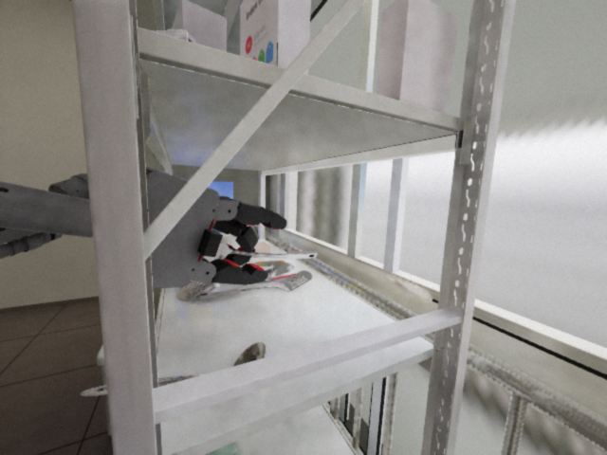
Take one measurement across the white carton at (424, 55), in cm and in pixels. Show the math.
Actual span ≈ 12.0 cm
Edge pixels: (379, 50), (454, 59)
Span in the image = sqrt((454 - 379)^2 + (59 - 50)^2) = 76 px
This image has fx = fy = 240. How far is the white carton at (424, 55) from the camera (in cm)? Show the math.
Depth = focal length * actual span / span in the image = 240 * 12.0 / 76 = 37.9 cm
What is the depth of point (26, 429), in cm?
120.2
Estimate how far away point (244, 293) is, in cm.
68.0
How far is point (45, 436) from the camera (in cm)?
117.4
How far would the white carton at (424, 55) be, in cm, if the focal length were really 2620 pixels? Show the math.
Depth = focal length * actual span / span in the image = 2620 * 12.0 / 76 = 413.7 cm
